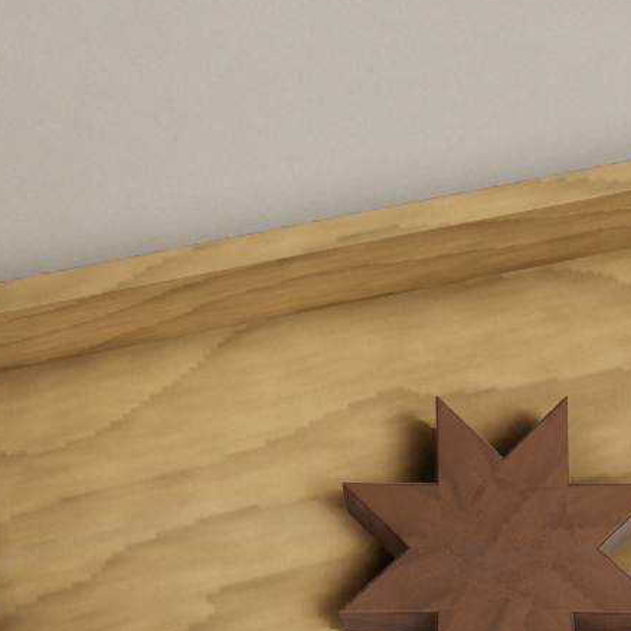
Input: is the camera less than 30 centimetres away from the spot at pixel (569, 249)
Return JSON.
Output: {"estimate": true}
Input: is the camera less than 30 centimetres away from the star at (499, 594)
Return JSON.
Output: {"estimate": true}
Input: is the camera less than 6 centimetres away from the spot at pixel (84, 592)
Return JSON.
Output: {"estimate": false}
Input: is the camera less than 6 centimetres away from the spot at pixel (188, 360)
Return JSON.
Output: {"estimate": false}
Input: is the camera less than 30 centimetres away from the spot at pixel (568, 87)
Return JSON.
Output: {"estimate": true}
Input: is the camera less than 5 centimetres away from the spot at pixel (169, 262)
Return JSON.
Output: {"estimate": false}
